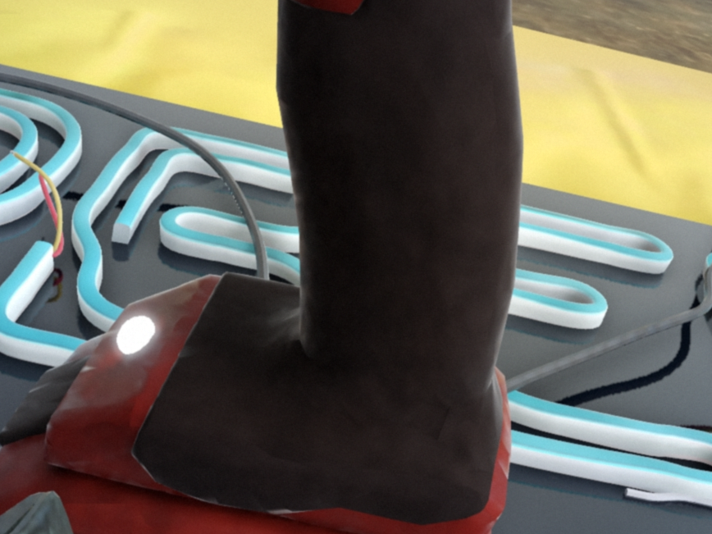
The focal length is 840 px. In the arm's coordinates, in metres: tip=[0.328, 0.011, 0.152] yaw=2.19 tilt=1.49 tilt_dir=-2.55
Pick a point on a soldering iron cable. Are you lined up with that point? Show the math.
Soldering iron cable: at (585, 353)
Going straight down, the gripper lands: below the picture
Error right in the picture ≈ 0.084 m
Error up in the picture ≈ 0.150 m
Picture right, in the arm's axes = (cos(yaw), sin(yaw)) = (cos(2.19), sin(2.19)) = (-0.580, 0.814)
Picture up, in the arm's axes = (-sin(yaw), cos(yaw)) = (-0.814, -0.580)
Move = error right * picture right + error up * picture up = 0.084 * (-0.580, 0.814) + 0.150 * (-0.814, -0.580) = (-0.171, -0.019) m
Goal = tip + move = (0.328, 0.011) + (-0.171, -0.019) = (0.157, -0.008) m
Distance to move = sqrt((-0.171)^2 + (-0.019)^2) = 0.172 m
Lined up (within 0.02 m)? 0.172 >= 0.02, so no
